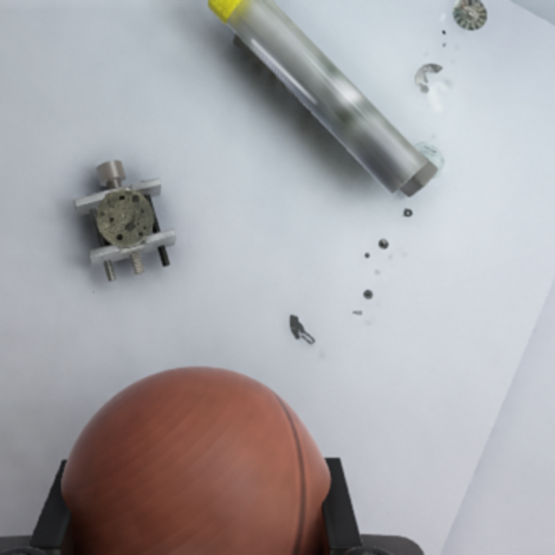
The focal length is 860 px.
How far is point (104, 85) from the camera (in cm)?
27.0
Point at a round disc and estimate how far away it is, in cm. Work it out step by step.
Position in the image: (466, 13)
Edge pixels: (452, 15), (486, 15)
Span in pixels = 486 - 452 = 34 px
True span ~ 1.2 cm
Depth = focal length * true span / span in pixels = 860 * 1.2 / 34 = 30.4 cm
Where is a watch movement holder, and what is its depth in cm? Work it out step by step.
Position in the image: (125, 217)
Edge pixels: (108, 161), (140, 274)
Span in pixels = sqrt((140 - 108)**2 + (274 - 161)**2) = 117 px
True span ~ 3.5 cm
Depth = focal length * true span / span in pixels = 860 * 3.5 / 117 = 25.7 cm
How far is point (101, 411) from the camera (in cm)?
19.1
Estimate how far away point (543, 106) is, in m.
0.287
